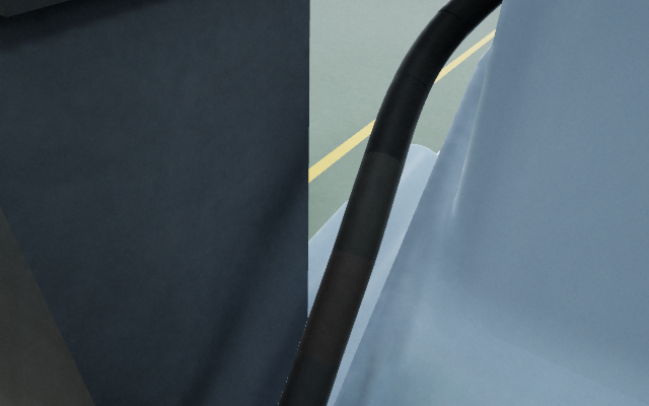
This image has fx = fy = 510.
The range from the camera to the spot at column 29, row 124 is 12.8 cm.
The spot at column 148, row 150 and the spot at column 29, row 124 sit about 4.0 cm from each other.
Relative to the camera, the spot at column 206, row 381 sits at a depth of 25.2 cm.
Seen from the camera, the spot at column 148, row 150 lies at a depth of 16.5 cm.
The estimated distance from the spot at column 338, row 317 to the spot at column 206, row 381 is 11.4 cm.
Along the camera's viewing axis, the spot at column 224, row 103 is 18.9 cm out.
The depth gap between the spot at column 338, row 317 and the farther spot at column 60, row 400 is 4.4 cm.
